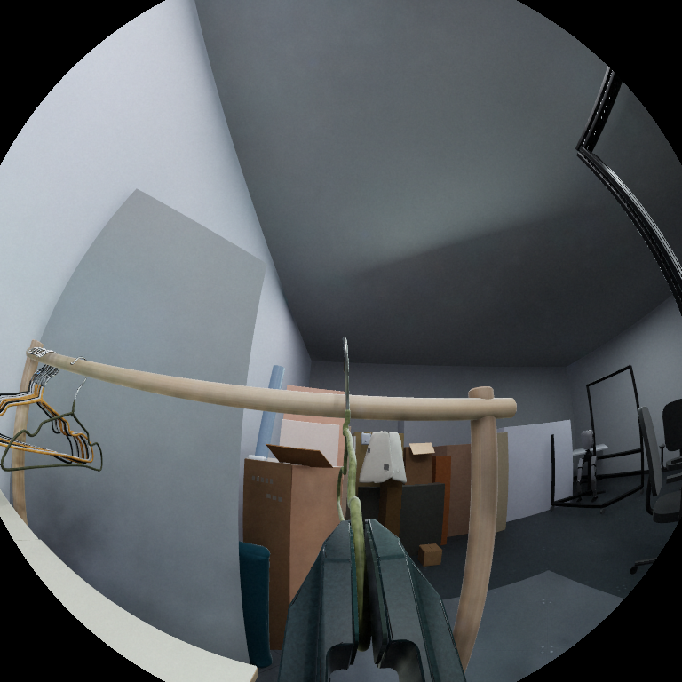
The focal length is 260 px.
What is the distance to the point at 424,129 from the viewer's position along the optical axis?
1.220 metres

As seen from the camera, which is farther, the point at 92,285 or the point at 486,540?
the point at 92,285

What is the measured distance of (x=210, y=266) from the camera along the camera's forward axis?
89.3cm

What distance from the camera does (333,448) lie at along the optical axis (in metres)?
1.609

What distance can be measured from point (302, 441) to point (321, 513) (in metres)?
0.621

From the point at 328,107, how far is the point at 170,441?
1824mm

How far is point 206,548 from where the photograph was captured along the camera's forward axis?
1.902 ft

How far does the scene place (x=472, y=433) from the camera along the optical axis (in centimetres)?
25.5

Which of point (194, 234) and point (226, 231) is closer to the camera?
point (194, 234)

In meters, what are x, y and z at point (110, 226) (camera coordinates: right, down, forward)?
(-0.778, -0.388, 0.590)

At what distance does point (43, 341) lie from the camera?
38.7 cm

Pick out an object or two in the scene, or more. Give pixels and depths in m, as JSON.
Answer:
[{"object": "olive hanger", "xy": [363, 593], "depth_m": 0.051}, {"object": "wooden clothes rack", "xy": [487, 465], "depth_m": 0.227}]

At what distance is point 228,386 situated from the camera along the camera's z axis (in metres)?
0.259

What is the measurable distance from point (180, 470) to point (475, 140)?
2.247 meters

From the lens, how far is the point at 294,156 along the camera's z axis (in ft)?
4.869

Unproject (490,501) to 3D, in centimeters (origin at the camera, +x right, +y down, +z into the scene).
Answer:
(15.6, 16.7, 20.9)

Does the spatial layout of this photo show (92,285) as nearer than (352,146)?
Yes

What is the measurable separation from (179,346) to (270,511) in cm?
70.3
